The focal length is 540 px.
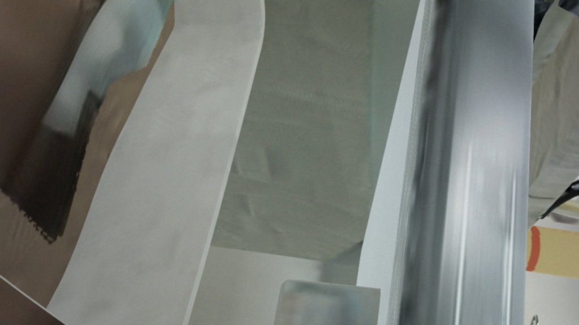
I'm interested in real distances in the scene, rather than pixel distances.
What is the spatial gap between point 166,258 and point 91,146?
7.2 centimetres

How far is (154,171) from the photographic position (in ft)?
1.01

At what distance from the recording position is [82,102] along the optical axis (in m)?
0.27

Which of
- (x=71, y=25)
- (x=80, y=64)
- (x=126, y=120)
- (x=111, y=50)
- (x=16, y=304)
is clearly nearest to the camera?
(x=16, y=304)

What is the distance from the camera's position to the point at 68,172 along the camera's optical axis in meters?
0.27

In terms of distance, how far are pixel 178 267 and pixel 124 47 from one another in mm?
125

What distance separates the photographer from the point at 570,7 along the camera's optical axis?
0.723 ft

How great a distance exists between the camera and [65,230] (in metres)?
0.27

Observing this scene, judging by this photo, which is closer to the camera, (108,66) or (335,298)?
(335,298)

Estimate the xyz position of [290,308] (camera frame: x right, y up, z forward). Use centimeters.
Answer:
(0.0, -3.8, 13.9)

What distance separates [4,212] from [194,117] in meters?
0.13

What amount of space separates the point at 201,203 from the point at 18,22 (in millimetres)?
136

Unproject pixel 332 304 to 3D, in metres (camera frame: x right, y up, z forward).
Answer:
(0.011, -0.037, 0.139)

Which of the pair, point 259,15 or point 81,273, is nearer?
point 81,273

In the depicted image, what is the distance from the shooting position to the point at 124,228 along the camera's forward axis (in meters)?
0.29

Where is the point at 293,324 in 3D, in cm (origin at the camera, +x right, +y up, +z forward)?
(0.1, -4.1, 13.8)

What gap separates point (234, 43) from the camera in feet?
1.20

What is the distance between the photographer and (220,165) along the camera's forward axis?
31.4 centimetres

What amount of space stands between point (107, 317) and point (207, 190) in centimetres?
8.4

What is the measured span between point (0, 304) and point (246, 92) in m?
0.24

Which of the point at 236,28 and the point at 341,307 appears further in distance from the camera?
the point at 236,28

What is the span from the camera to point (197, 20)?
0.36 meters

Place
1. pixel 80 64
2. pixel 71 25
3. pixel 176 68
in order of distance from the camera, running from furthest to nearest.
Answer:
1. pixel 176 68
2. pixel 80 64
3. pixel 71 25
